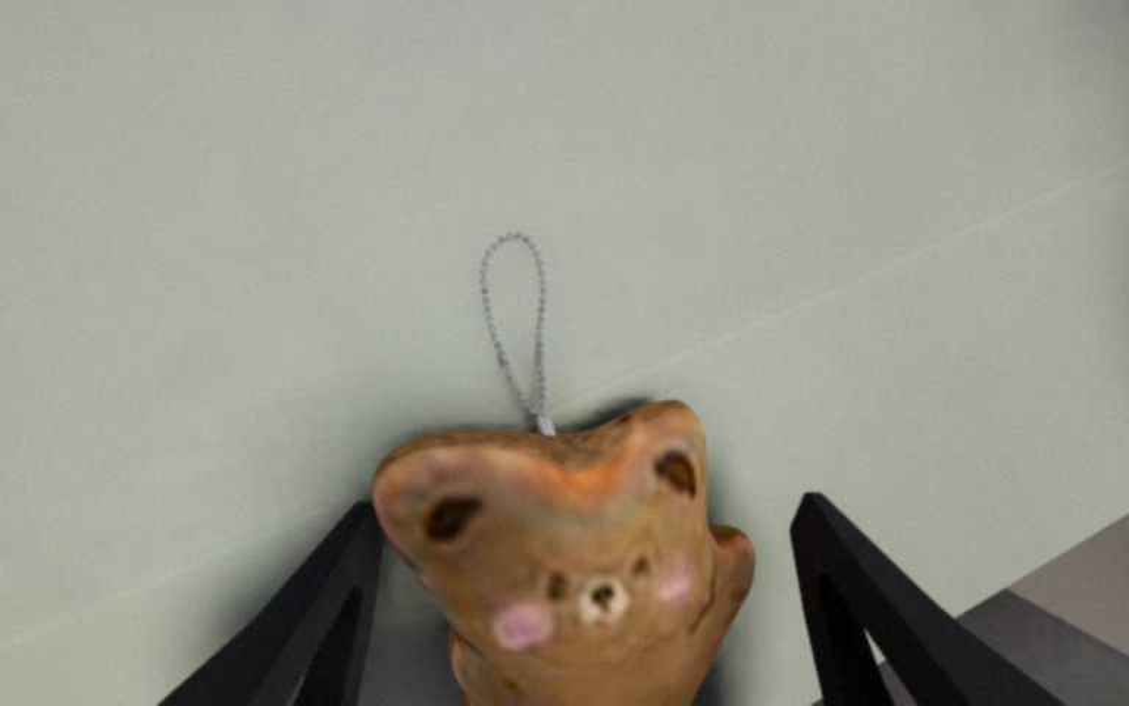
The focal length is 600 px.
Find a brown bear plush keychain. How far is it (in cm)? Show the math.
Location: (585, 552)
Endpoints: (404, 561), (699, 421)
Span in pixels = sqrt((699 - 404)**2 + (561 - 421)**2) = 327 px
Actual span ~ 6.9 cm
Depth = focal length * actual span / span in pixels = 600 * 6.9 / 327 = 12.7 cm
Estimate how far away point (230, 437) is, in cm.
14.0
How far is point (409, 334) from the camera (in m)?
0.15
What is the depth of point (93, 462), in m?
0.13
